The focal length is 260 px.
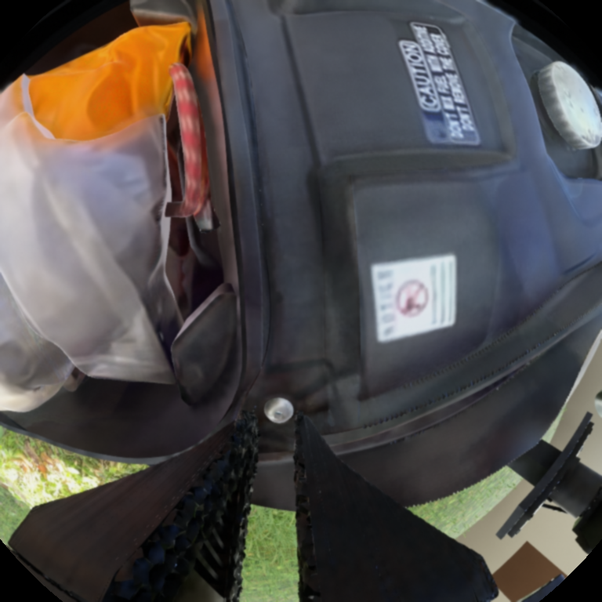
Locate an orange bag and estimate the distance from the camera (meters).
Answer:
(96, 84), 0.072 meters

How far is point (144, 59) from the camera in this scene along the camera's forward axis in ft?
0.289

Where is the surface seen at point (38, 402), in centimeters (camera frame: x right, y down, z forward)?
(-17.6, 6.8, 10.5)

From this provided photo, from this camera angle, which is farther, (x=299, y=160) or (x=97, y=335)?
(x=97, y=335)

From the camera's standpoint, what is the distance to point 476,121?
2.98 inches

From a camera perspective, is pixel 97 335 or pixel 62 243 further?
pixel 97 335

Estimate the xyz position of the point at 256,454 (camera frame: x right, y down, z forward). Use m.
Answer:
(-0.016, 0.055, 0.083)

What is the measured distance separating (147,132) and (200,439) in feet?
0.536

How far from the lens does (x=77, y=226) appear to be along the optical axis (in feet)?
0.294

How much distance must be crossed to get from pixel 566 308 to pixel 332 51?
0.158m

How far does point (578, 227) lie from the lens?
0.272 feet

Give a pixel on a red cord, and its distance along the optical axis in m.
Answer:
(195,146), 0.114 m

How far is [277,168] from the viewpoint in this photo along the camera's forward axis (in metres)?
0.084

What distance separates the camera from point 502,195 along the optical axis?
0.076 metres

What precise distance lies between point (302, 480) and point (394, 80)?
0.127 m

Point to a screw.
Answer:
[277, 415]

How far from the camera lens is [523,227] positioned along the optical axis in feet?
0.265

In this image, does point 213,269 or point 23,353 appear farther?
point 213,269

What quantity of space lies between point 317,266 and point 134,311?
113mm

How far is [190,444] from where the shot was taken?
0.331ft
